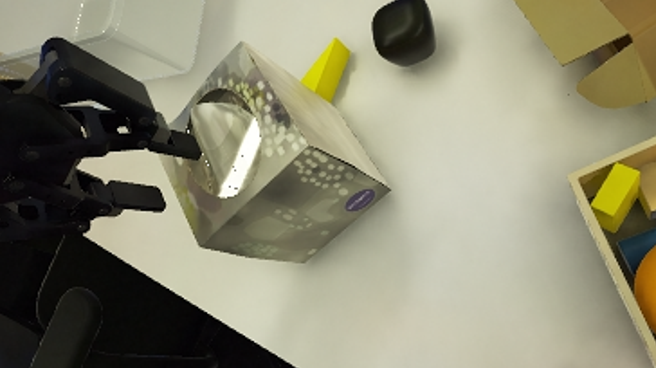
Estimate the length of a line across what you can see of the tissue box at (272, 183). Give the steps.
Real size ~ 16.4 cm
Opposite edges: (196, 93), (324, 245)
Size in pixels = sqrt((324 - 196)**2 + (245 - 93)**2) = 199 px
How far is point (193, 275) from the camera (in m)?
0.516
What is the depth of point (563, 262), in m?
0.342
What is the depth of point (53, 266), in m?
1.092
